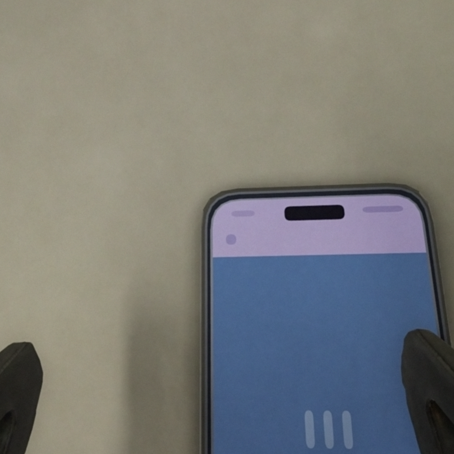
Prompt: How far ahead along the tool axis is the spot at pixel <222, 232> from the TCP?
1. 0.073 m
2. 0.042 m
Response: 2. 0.042 m

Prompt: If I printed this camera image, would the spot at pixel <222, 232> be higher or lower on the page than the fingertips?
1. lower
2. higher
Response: 2. higher

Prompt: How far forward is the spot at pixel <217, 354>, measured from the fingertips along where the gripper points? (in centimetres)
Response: 1.4 cm

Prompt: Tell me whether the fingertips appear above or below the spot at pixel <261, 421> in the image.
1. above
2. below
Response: 1. above

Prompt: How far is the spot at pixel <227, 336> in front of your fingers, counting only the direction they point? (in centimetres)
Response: 1.8 cm

